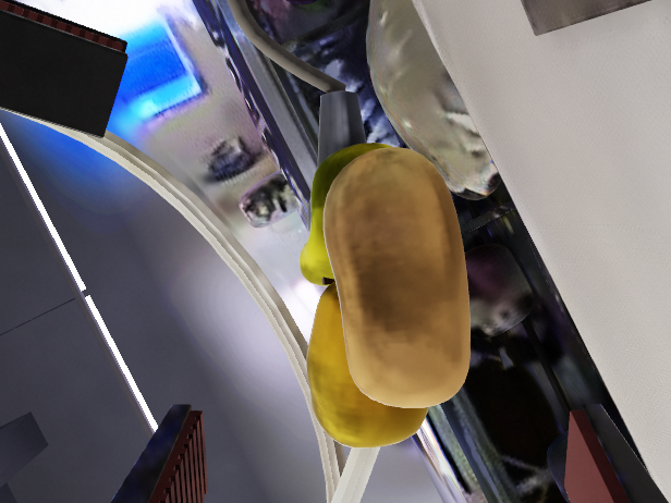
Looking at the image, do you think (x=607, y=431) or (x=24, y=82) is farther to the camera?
(x=24, y=82)

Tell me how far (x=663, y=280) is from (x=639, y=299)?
0.09 meters

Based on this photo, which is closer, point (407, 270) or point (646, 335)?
point (407, 270)

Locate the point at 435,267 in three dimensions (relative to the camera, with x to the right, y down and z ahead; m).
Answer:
(0.031, 0.005, 0.249)

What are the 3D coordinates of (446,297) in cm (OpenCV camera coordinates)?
(3.5, 1.5, 25.1)

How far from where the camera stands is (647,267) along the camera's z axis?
88.9 centimetres

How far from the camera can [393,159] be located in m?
0.25

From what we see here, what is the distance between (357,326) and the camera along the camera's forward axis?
0.24 metres

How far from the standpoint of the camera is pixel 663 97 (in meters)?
0.70

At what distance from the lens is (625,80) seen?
743mm

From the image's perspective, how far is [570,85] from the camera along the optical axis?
33.67 inches

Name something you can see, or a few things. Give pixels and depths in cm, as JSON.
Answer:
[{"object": "grey cable", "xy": [327, 83], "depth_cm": 26.8}, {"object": "white cord", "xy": [358, 478], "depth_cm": 26.8}]

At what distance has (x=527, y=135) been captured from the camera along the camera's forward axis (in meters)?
1.03

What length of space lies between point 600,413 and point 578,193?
32.60 inches

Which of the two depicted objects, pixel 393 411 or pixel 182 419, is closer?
pixel 182 419

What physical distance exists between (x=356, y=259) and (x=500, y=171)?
3.290 feet

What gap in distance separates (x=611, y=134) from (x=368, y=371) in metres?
0.66

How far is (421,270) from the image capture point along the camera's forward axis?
9.69 inches
